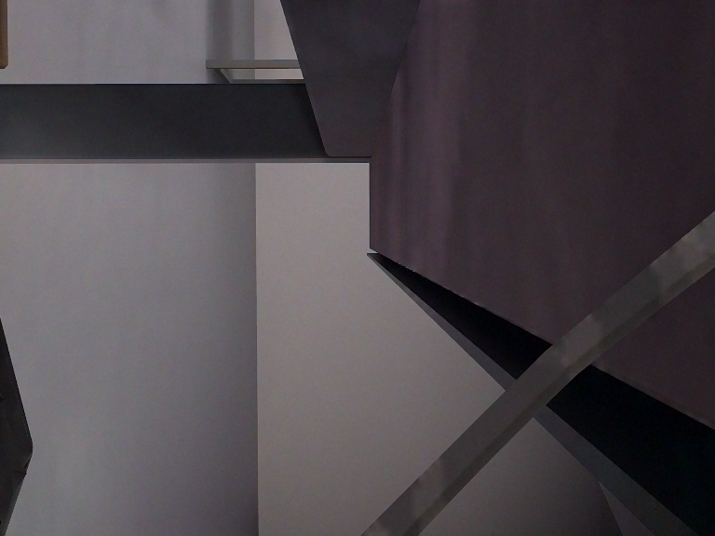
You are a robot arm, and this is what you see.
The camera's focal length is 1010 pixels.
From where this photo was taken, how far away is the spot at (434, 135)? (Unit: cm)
19.5 cm.
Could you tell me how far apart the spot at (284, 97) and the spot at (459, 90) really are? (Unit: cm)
58.7 cm.
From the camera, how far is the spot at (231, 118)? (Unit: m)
0.727 m.
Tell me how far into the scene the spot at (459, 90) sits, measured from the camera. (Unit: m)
0.151 m.
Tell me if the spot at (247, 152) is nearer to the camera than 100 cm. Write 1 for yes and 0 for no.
1
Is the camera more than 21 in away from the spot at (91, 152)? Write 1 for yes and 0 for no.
1
